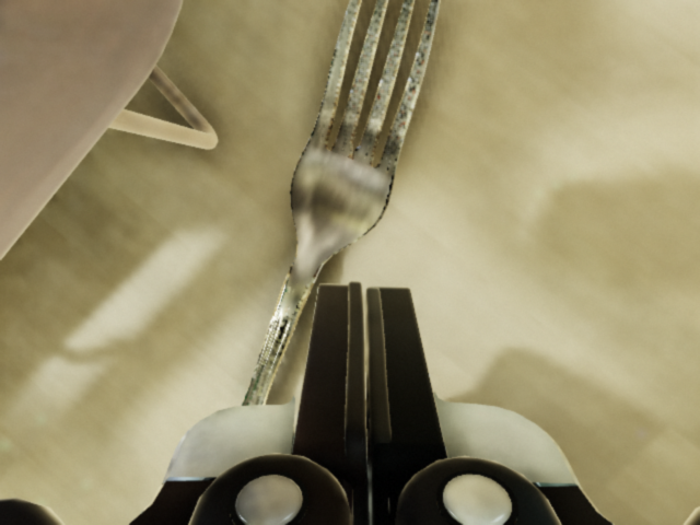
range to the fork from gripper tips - 6.6 cm
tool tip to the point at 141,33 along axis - 1.5 cm
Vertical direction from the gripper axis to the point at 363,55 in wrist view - up
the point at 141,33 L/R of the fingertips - left
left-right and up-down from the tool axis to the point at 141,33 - left by 3.4 cm, up by 4.6 cm
